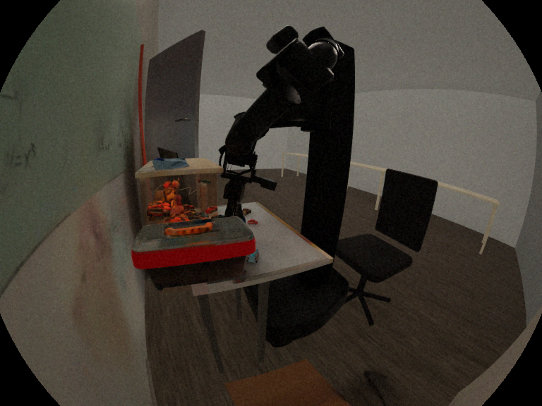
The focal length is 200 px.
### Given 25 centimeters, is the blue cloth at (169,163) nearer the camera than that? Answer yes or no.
No.

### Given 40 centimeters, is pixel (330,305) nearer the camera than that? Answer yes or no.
No.

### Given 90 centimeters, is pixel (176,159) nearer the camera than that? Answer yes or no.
Yes.

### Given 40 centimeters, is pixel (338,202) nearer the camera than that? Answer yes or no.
No.

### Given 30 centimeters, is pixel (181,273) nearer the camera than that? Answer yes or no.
No.

